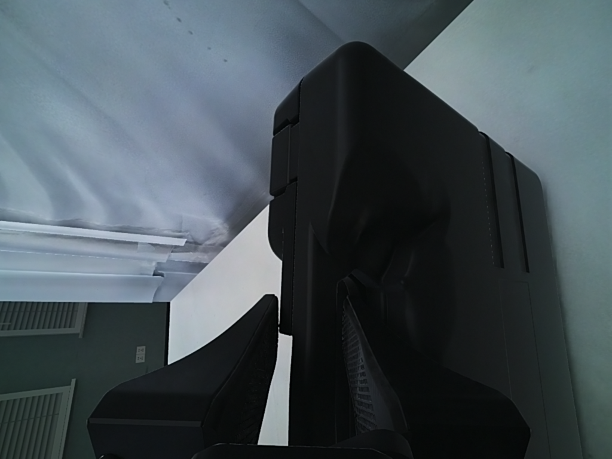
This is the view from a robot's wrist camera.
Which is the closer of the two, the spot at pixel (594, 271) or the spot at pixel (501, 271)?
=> The spot at pixel (501, 271)
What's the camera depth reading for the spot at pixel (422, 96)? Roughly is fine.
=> 13 centimetres
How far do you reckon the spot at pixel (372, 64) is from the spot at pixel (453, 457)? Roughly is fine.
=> 12 centimetres
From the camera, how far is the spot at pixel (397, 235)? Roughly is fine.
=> 12 centimetres
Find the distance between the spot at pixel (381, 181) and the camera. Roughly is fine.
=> 11 centimetres
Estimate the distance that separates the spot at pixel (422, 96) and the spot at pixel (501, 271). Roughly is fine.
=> 10 centimetres
